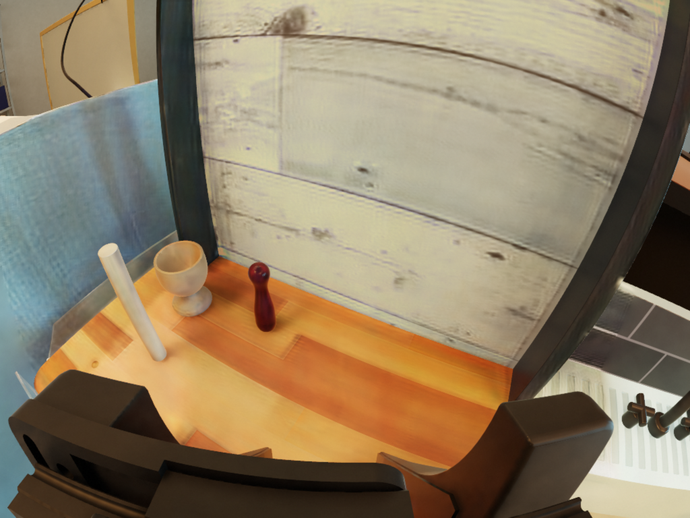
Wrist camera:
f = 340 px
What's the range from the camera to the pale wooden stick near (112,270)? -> The pale wooden stick near (112,270) has a depth from the camera of 18.2 cm.
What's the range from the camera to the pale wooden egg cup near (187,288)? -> The pale wooden egg cup near (187,288) has a depth from the camera of 26.5 cm.
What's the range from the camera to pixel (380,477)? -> Pixel (380,477) has a depth from the camera of 3.2 cm.
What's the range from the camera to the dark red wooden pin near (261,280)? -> The dark red wooden pin near (261,280) has a depth from the camera of 24.6 cm.
